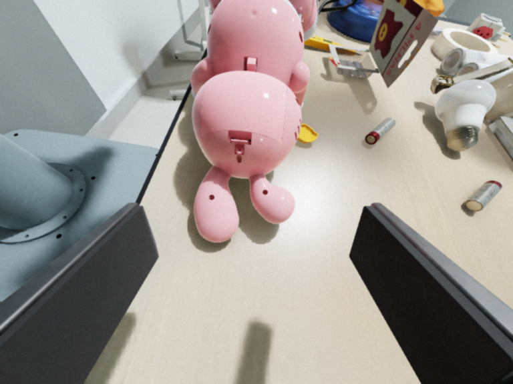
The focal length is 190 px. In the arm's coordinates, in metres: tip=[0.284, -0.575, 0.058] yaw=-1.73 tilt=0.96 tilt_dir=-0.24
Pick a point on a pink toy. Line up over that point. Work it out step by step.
Pink toy: at (272, 50)
Going straight down, the gripper lands at: (243, 260)
Gap right in the picture ≈ 0.012 m
Gap up in the picture ≈ 0.139 m
Picture right, in the arm's axes = (cos(yaw), sin(yaw)) = (cos(-1.73), sin(-1.73)) = (-0.159, -0.987)
Picture up, in the arm's axes = (-sin(yaw), cos(yaw)) = (0.987, -0.159)
Move = gap right × picture right + gap up × picture up = 0.012 × (-0.159, -0.987) + 0.139 × (0.987, -0.159) = (0.135, -0.034) m
New position = tip + move = (0.284, -0.575) + (0.135, -0.034) = (0.419, -0.609) m
Distance to move = √(0.135² + (-0.034)²) = 0.139 m
Lined up before the move (within 0.02 m)? 0.139 ≥ 0.02, so no
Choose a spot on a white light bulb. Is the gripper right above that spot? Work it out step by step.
White light bulb: at (467, 123)
Going straight down, the gripper lands at: (243, 260)
Gap right in the picture ≈ 0.263 m
Gap up in the picture ≈ 0.159 m
Picture right, in the arm's axes = (cos(yaw), sin(yaw)) = (cos(-1.73), sin(-1.73)) = (-0.159, -0.987)
Picture up, in the arm's axes = (-sin(yaw), cos(yaw)) = (0.987, -0.159)
Move = gap right × picture right + gap up × picture up = 0.263 × (-0.159, -0.987) + 0.159 × (0.987, -0.159) = (0.115, -0.285) m
New position = tip + move = (0.284, -0.575) + (0.115, -0.285) = (0.399, -0.860) m
Distance to move = √(0.115² + (-0.285)²) = 0.307 m
Lined up (within 0.02 m)? 0.307 ≥ 0.02, so no
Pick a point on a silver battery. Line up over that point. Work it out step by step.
Silver battery: at (494, 188)
Going straight down, the gripper lands at: (243, 260)
Gap right in the picture ≈ 0.269 m
Gap up in the picture ≈ 0.078 m
Picture right, in the arm's axes = (cos(yaw), sin(yaw)) = (cos(-1.73), sin(-1.73)) = (-0.159, -0.987)
Picture up, in the arm's axes = (-sin(yaw), cos(yaw)) = (0.987, -0.159)
Move = gap right × picture right + gap up × picture up = 0.269 × (-0.159, -0.987) + 0.078 × (0.987, -0.159) = (0.034, -0.278) m
New position = tip + move = (0.284, -0.575) + (0.034, -0.278) = (0.318, -0.853) m
Distance to move = √(0.034² + (-0.278)²) = 0.280 m
Lined up before the move (within 0.02 m)? 0.280 ≥ 0.02, so no
